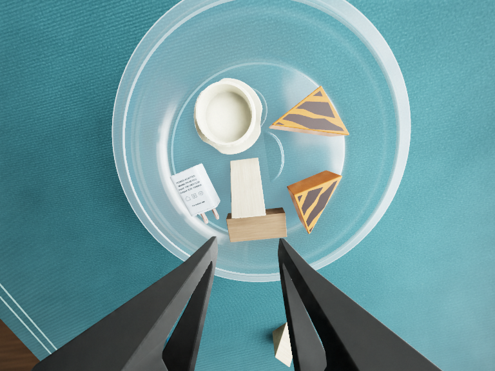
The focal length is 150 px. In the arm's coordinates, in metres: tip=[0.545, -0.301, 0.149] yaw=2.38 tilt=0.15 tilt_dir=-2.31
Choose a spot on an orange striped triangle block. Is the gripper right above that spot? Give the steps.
Orange striped triangle block: at (317, 120)
Where the gripper would land: (249, 208)
Gap right in the picture: about 0.049 m
Gap up in the picture: about 0.084 m
Picture right, in the arm's axes = (cos(yaw), sin(yaw)) = (cos(2.38), sin(2.38)) = (-0.724, 0.690)
Picture up, in the arm's axes = (-sin(yaw), cos(yaw)) = (-0.690, -0.724)
Move = gap right * picture right + gap up * picture up = 0.049 * (-0.724, 0.690) + 0.084 * (-0.690, -0.724) = (-0.093, -0.027) m
Goal = tip + move = (0.545, -0.301) + (-0.093, -0.027) = (0.452, -0.328) m
Distance to move = sqrt((-0.093)^2 + (-0.027)^2) = 0.097 m
Lined up (within 0.02 m)? 0.097 >= 0.02, so no
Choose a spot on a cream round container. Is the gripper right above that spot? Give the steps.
Cream round container: at (230, 134)
Where the gripper would land: (249, 208)
Gap right in the picture: about -0.018 m
Gap up in the picture: about 0.074 m
Picture right, in the arm's axes = (cos(yaw), sin(yaw)) = (cos(2.38), sin(2.38)) = (-0.724, 0.690)
Picture up, in the arm's axes = (-sin(yaw), cos(yaw)) = (-0.690, -0.724)
Move = gap right * picture right + gap up * picture up = -0.018 * (-0.724, 0.690) + 0.074 * (-0.690, -0.724) = (-0.038, -0.066) m
Goal = tip + move = (0.545, -0.301) + (-0.038, -0.066) = (0.507, -0.367) m
Distance to move = sqrt((-0.038)^2 + (-0.066)^2) = 0.076 m
Lined up (within 0.02 m)? 0.076 >= 0.02, so no
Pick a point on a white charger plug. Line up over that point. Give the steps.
White charger plug: at (189, 187)
Where the gripper would land: (249, 208)
Gap right in the picture: about -0.055 m
Gap up in the picture: about 0.027 m
Picture right, in the arm's axes = (cos(yaw), sin(yaw)) = (cos(2.38), sin(2.38)) = (-0.724, 0.690)
Picture up, in the arm's axes = (-sin(yaw), cos(yaw)) = (-0.690, -0.724)
Move = gap right * picture right + gap up * picture up = -0.055 * (-0.724, 0.690) + 0.027 * (-0.690, -0.724) = (0.021, -0.057) m
Goal = tip + move = (0.545, -0.301) + (0.021, -0.057) = (0.566, -0.358) m
Distance to move = sqrt(0.021^2 + (-0.057)^2) = 0.061 m
Lined up before moving (within 0.02 m)? 0.061 >= 0.02, so no
